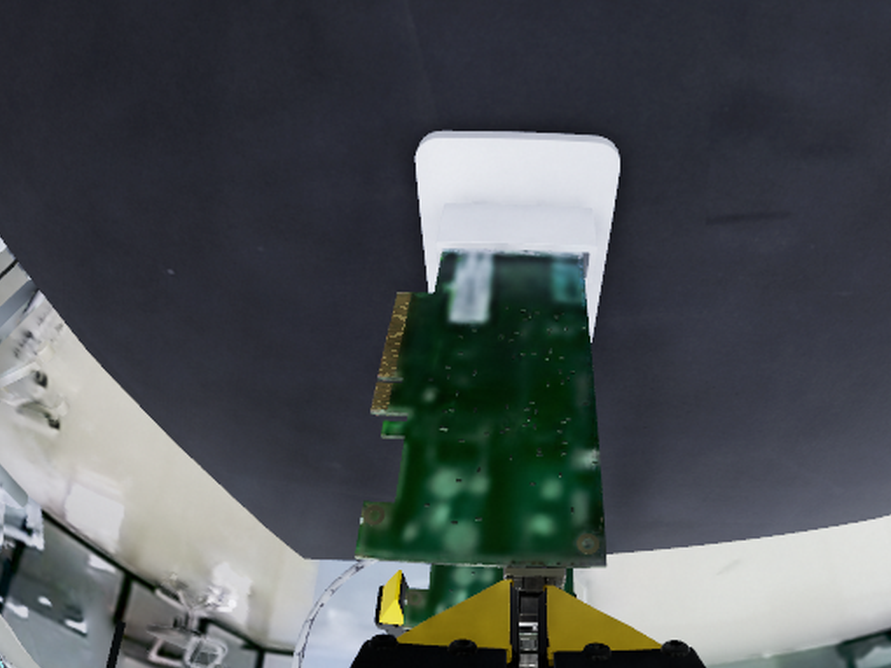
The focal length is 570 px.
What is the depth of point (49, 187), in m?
0.21
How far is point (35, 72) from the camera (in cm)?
16.4
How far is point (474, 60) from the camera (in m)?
0.18
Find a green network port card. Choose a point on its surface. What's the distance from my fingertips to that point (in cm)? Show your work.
Where the fingertips would meet: at (527, 638), depth: about 10.6 cm
Green network port card: at (505, 345), depth: about 18.1 cm
Forward = object depth - fingertip depth = 18.1 - 10.6 = 7.5 cm
Right of the fingertips: about -0.7 cm
Down from the fingertips: about -6.0 cm
Straight-line distance = sqrt(forward^2 + right^2 + down^2) = sqrt(7.5^2 + (-0.7)^2 + (-6.0)^2) = 9.6 cm
